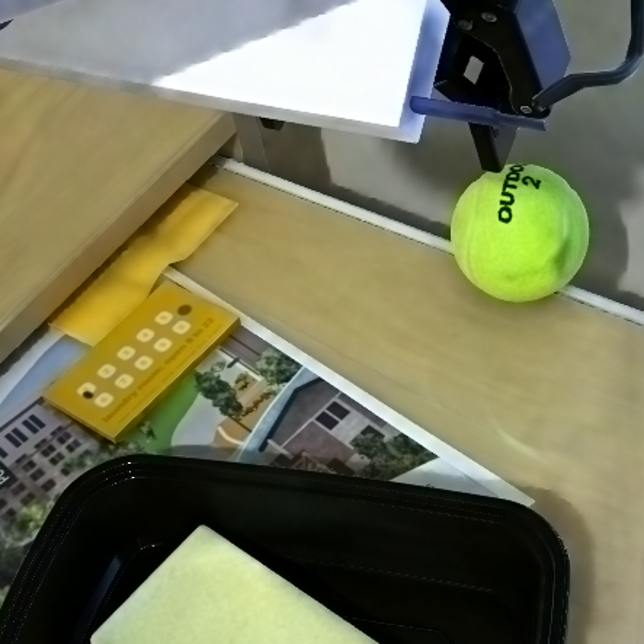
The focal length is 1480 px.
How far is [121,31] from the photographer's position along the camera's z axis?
40.6 centimetres

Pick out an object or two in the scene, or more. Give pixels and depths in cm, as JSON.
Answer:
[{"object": "yellow rectangular box", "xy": [167, 339], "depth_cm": 73.8}, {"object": "green ball", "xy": [510, 239], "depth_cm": 68.0}]

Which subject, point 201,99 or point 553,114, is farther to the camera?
point 553,114

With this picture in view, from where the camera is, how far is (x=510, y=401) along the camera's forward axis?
27.02 inches

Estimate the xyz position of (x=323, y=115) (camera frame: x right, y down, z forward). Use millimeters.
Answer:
(0, -53, 383)

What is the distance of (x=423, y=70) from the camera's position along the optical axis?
383 mm

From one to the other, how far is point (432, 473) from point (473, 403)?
0.149 ft

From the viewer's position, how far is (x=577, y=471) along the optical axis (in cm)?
65.3

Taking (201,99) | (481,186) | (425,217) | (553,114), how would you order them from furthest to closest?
1. (425,217)
2. (553,114)
3. (481,186)
4. (201,99)

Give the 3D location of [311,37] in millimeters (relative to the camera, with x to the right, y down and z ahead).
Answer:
(-3, -74, 385)

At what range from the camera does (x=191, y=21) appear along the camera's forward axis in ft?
1.31

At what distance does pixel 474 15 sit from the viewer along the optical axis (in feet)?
1.53

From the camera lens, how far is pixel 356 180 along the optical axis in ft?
3.21

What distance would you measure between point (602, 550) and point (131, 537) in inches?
8.04

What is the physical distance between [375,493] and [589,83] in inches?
10.75

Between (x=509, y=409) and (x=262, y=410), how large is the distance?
0.12 metres

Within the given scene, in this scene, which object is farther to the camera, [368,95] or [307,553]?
[307,553]

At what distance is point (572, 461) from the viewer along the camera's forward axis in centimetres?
65.7
